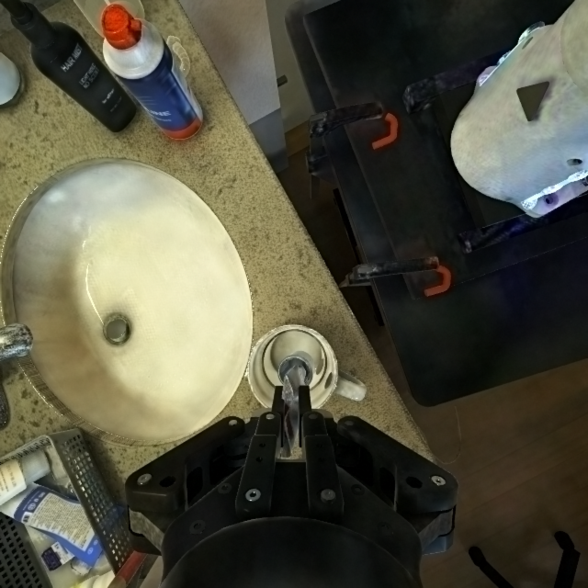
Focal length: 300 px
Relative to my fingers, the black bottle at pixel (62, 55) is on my left.
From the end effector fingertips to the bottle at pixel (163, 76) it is 35.7 cm.
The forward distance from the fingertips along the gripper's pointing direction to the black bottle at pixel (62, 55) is 15.4 cm.
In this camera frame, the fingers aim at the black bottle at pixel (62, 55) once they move up.
